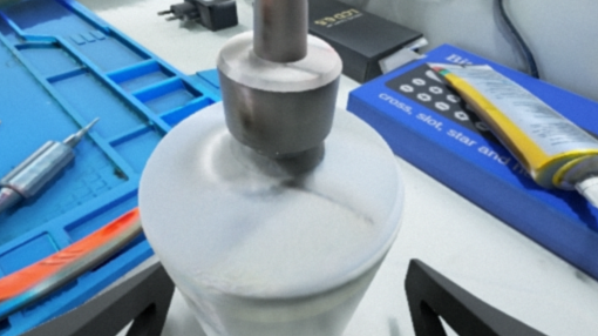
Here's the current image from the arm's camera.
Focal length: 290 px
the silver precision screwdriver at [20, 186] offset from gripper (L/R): Left by 140 mm
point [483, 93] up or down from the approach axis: Up
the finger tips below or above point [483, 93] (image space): Below
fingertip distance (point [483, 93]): 172 mm
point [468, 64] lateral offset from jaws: Right by 152 mm
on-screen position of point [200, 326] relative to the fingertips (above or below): Below
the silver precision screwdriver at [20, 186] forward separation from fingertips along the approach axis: 55 mm
